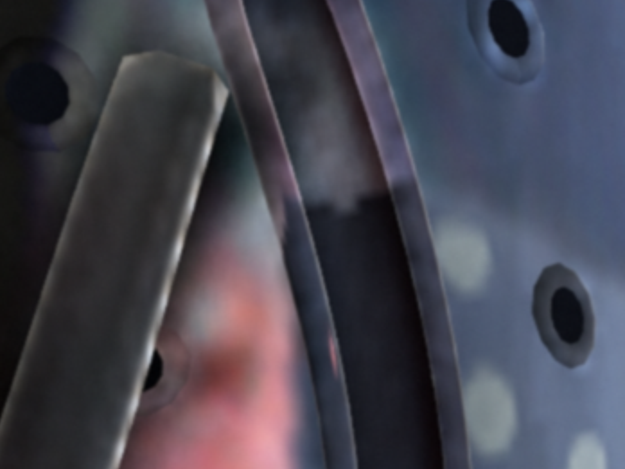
Need depth of point <572, 390> from the camera. Round it. Reply in plain English.
Around 0.08m.
Need depth of point <17, 327> from the camera. Round it. Reply in plain English.
Around 0.07m.
Need depth of point <410, 358> from the camera. Round it. Reply in plain English.
Around 0.08m.
Need depth of point <176, 96> from the camera. Round it. Reply in plain English.
Around 0.05m.
Need depth of point <458, 272> from the camera. Round it. Reply in plain English.
Around 0.07m.
Need depth of point <575, 58> from the camera. Round it. Reply in plain English.
Around 0.08m.
